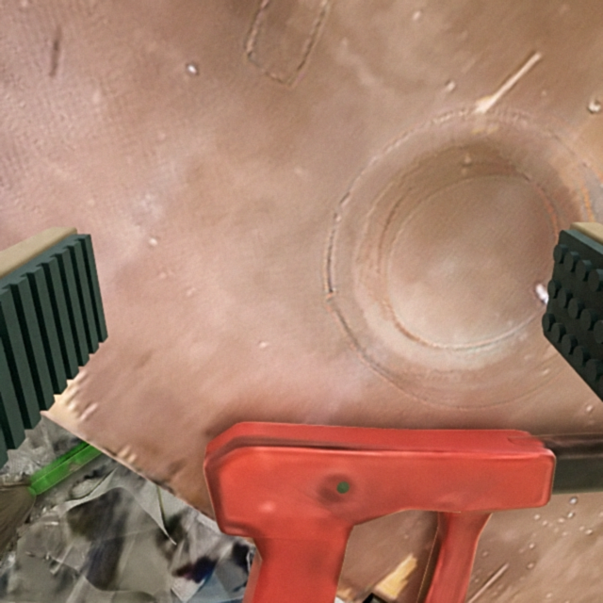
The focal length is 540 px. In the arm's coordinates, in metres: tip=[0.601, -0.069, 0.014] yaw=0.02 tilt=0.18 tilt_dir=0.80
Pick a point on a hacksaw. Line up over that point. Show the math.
Hacksaw: pixel (350, 467)
Spot straight below the gripper: (287, 216)
Offset right in the picture ≈ 0.018 m
Offset up in the picture ≈ -0.083 m
Picture right, in the arm's axes = (cos(yaw), sin(yaw)) = (cos(0.02), sin(0.02)) = (1.000, 0.020)
Picture up, in the arm's axes = (-sin(yaw), cos(yaw)) = (-0.020, 1.000)
Move = offset right × picture right + offset up × picture up = 0.018 × (1.000, 0.020) + (-0.083) × (-0.020, 1.000) = (0.020, -0.083) m
New position = tip + move = (0.601, -0.069) + (0.020, -0.083) = (0.621, -0.152) m
Length of the move = √(0.020² + (-0.083)²) = 0.085 m
Lined up before moving (within 0.02 m)? 0.085 ≥ 0.02, so no
